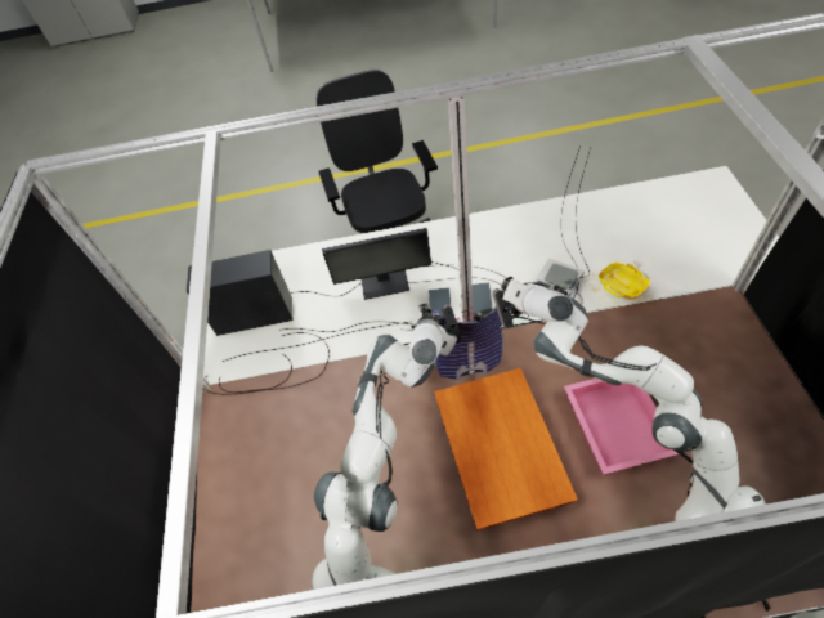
Do you know how wide the board located at (513,488) is? Answer in a sentence. The real width of the board located at (513,488) is about 0.36 meters.
From end to end, how long is the board located at (513,488)? Answer in a sentence. The overall length of the board located at (513,488) works out to 0.55 meters.
distance the yellow box located at (632,273) and the board located at (513,488)
Answer in a sentence. The actual distance between the yellow box located at (632,273) and the board located at (513,488) is close to 1.17 meters.
Length of the straight line joining the screen located at (411,252) and the weighing pan located at (560,276)? Answer in a sentence. The distance of the screen located at (411,252) from the weighing pan located at (560,276) is about 0.69 meters.
